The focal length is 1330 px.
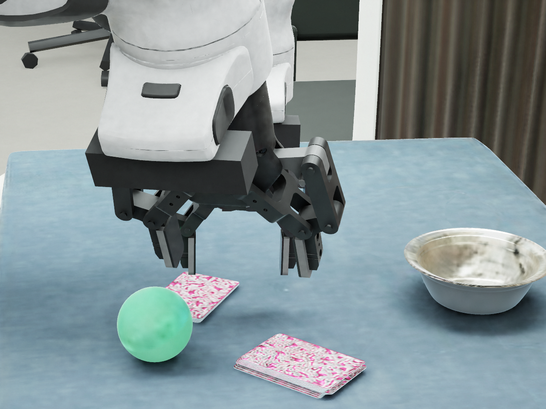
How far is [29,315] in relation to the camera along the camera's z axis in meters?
1.200

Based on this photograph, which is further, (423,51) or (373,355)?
(423,51)

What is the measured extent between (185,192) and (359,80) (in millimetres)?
1290

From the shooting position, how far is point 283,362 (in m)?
1.103

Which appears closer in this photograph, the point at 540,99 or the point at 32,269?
the point at 32,269

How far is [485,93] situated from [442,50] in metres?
0.095

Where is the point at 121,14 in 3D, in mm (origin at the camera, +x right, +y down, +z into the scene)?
(-82, -102, 716)

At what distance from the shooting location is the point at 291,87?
1.128 m

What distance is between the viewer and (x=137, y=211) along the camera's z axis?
0.864 meters

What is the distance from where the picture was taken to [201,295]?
1.234 meters

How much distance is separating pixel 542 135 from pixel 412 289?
0.695 metres

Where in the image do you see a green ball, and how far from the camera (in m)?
(167, 330), 1.088 m

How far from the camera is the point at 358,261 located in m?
1.325

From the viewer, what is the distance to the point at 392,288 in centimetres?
126.7

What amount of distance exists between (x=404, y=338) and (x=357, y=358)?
0.188 feet

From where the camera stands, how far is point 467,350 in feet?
3.777

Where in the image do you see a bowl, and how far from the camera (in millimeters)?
[457,274], 1282 millimeters

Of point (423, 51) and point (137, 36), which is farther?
point (423, 51)

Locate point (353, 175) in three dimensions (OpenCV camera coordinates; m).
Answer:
(0.094, -0.034, 1.557)
